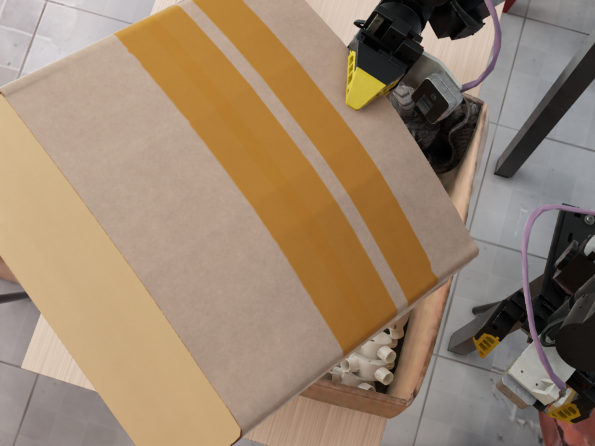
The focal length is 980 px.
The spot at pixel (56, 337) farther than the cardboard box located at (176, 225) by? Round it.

Approx. 28 inches.

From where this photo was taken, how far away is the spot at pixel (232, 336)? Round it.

Approx. 35 inches.

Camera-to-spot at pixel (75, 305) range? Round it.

Approx. 41 inches.

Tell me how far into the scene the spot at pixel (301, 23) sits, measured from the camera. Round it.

Approx. 41 inches.

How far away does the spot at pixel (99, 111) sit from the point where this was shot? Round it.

Approx. 37 inches.

